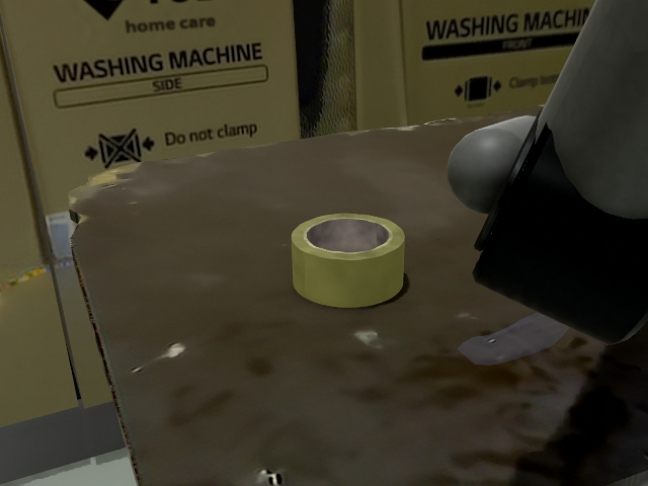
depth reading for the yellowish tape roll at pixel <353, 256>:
61 centimetres
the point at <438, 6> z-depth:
150 centimetres
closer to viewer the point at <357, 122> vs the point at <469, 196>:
the point at <469, 196>
